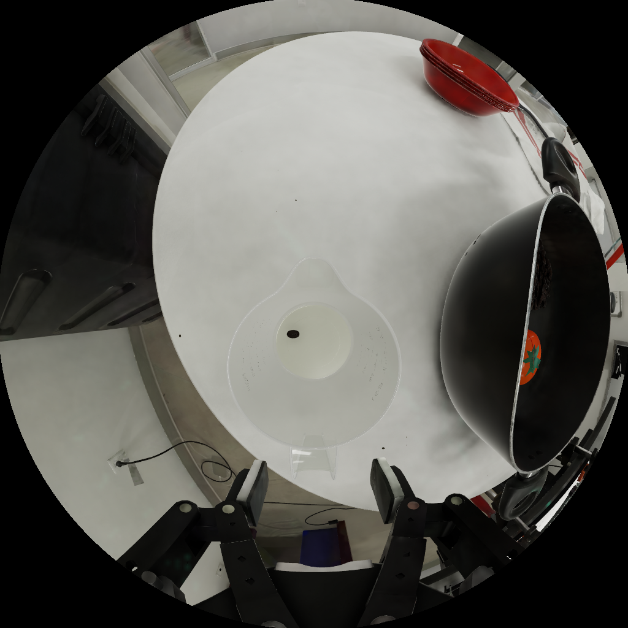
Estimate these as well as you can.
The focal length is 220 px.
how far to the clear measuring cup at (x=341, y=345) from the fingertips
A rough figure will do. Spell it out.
Ten centimetres
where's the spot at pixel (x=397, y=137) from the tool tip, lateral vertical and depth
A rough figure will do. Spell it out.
Right nine centimetres; up twenty-eight centimetres; forward six centimetres
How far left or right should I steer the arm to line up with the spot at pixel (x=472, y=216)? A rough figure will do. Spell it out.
Right seventeen centimetres
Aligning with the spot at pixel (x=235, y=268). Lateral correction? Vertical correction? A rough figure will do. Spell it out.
Left seven centimetres; up thirteen centimetres
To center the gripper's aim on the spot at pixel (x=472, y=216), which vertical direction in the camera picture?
Up
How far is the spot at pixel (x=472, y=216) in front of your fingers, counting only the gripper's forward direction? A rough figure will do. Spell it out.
Six centimetres
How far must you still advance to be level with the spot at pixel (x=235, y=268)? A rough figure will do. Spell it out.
Six centimetres
